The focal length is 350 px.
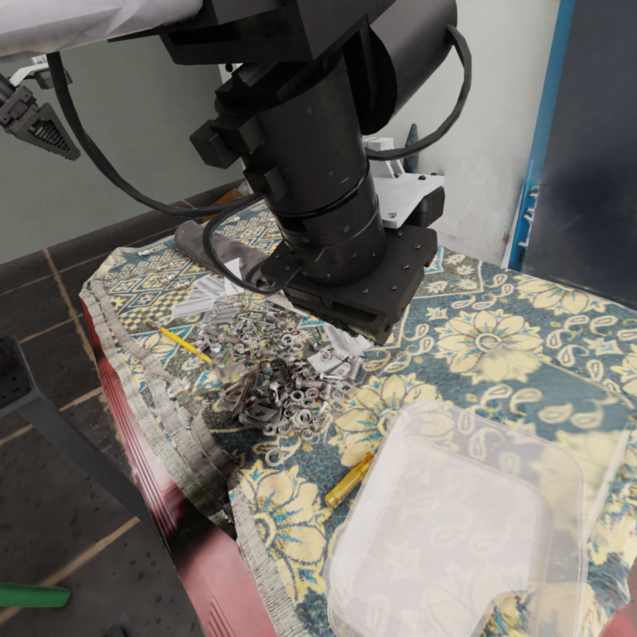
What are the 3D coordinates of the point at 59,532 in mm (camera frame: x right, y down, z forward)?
(-860, 710, 1171)

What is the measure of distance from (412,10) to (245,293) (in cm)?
62.8

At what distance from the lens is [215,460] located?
1.526 feet

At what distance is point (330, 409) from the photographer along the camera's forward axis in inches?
19.96

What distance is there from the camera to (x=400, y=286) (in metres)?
0.20

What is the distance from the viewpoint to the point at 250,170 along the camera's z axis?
153mm

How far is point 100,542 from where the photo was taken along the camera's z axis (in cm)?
113.3

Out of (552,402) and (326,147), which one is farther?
(552,402)

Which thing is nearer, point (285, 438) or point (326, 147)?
point (326, 147)

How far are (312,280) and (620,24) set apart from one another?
954mm

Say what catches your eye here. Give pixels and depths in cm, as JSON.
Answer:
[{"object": "yellow screwdriver", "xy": [359, 467], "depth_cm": 41.9}, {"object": "green plastic chair", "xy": [51, 594], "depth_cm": 96.8}, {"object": "translucent plastic box", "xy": [501, 524], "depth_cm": 37.0}]

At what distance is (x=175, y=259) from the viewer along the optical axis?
896 mm

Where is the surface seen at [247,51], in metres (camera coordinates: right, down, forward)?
(-0.024, -0.092, 0.121)

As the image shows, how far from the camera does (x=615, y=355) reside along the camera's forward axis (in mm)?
525

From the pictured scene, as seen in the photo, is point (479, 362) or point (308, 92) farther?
point (479, 362)

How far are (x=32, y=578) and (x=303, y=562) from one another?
4.054 ft

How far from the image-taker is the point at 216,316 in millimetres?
682

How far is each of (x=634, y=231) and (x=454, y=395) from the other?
727mm
